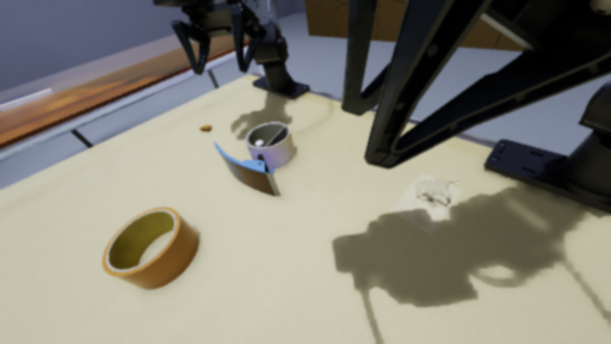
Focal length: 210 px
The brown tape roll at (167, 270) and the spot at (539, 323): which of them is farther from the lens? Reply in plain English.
The brown tape roll at (167, 270) is the more distant one.
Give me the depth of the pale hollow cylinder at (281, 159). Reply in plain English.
Estimated at 0.369 m.
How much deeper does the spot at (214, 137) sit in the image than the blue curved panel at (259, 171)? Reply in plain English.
Approximately 0.189 m.
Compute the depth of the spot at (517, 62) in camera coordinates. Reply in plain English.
Approximately 0.068 m.
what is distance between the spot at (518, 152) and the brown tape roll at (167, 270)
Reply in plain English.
It comes to 0.495 m.
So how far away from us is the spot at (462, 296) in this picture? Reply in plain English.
Estimated at 0.207 m.
